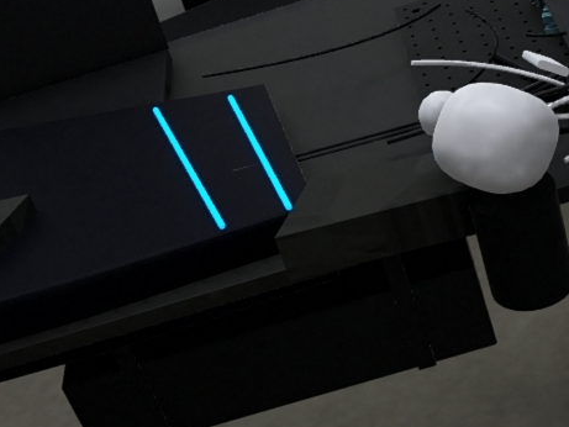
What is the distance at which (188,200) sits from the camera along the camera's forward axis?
137.1 cm

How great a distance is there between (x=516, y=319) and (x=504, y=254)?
4.335 feet

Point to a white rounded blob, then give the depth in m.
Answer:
(479,143), 1.104 m

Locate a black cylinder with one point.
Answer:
[532, 237]

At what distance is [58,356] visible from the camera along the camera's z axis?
135.4cm

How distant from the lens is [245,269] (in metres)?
1.313

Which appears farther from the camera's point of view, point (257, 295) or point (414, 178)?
point (257, 295)

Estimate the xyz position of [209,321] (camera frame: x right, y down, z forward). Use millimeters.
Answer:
(-81, 117, 1471)

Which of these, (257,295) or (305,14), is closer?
(257,295)

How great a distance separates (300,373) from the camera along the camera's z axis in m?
1.463

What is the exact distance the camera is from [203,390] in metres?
1.469

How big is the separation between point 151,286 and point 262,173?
0.535 feet

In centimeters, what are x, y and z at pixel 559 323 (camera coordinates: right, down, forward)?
(50.1, 20.1, 243.7)

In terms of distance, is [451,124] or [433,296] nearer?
[451,124]

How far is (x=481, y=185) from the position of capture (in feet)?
3.692

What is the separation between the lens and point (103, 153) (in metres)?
1.515

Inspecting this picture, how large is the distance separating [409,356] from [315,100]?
1.033 feet

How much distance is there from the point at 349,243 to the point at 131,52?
0.627 m

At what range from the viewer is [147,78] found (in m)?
1.696
